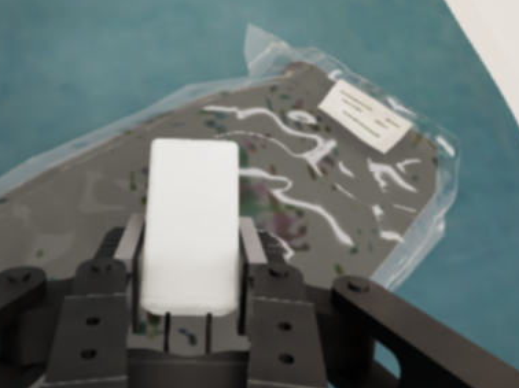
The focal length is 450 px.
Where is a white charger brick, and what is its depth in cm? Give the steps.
Position in the image: (203, 192)
Opposite edges: (188, 315), (194, 140)
Size in the image = √((194 − 188)² + (315 − 140)²) = 175 px
Physical size ≈ 5.1 cm
Depth = focal length × physical size / size in the image = 450 × 5.1 / 175 = 13.1 cm
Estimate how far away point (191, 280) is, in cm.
12.3
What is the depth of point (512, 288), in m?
0.206
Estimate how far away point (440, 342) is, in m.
0.088
